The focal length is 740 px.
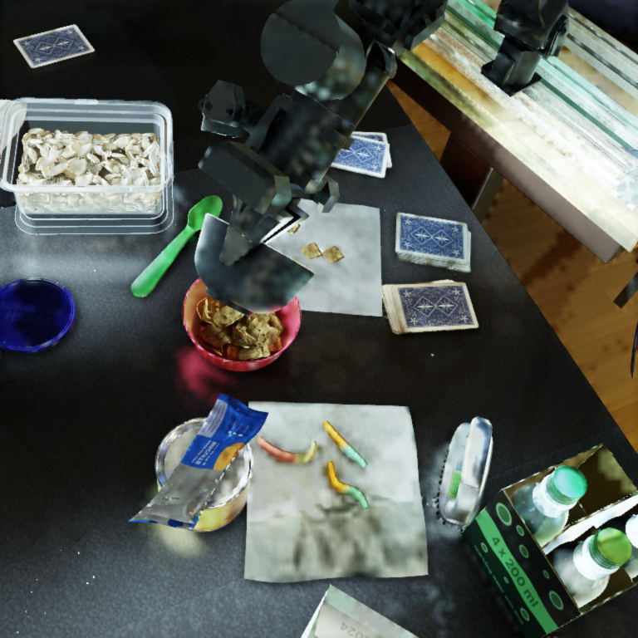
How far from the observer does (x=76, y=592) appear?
62.3 centimetres

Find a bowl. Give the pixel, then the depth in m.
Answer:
[266,266], 0.631 m

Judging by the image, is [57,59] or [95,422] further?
[57,59]

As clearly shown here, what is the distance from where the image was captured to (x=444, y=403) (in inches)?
30.52

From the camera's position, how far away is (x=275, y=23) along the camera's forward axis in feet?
1.62

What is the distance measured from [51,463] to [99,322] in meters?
0.16

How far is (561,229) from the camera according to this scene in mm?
1976

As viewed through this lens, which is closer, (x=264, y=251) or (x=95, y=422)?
(x=264, y=251)

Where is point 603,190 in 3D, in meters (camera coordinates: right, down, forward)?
(0.388, -0.175, 1.007)

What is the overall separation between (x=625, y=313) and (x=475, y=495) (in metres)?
1.36

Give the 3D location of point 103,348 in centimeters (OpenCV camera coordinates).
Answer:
(-22.0, 3.0, 75.3)

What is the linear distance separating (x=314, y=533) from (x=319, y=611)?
0.32 metres

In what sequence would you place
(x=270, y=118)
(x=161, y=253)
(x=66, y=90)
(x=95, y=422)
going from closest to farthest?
(x=270, y=118) < (x=95, y=422) < (x=161, y=253) < (x=66, y=90)

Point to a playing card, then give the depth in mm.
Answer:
(59, 46), 988 mm

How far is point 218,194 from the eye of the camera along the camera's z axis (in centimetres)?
88.9

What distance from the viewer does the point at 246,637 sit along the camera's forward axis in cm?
62.3

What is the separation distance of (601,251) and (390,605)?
2.031 feet

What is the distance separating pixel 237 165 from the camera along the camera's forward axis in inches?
20.56

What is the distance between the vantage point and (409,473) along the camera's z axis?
2.374 ft
